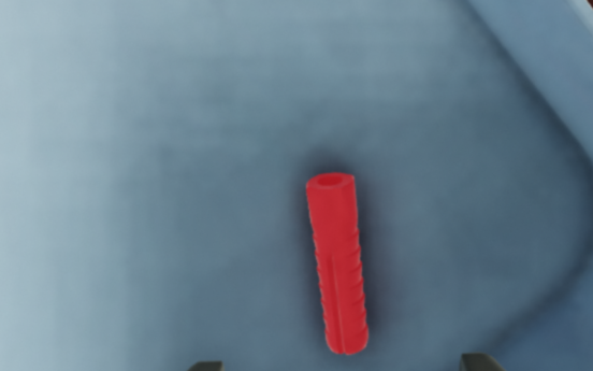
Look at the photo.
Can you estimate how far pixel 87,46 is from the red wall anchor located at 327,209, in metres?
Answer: Looks like 0.037 metres.
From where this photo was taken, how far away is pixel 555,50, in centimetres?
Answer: That's 11.5 centimetres.
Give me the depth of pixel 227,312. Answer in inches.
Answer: The depth is 5.9 inches.
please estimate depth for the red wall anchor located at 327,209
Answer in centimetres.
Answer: 13.9 centimetres or so.
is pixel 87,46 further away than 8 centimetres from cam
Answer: yes
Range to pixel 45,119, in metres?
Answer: It's 0.140 metres away.
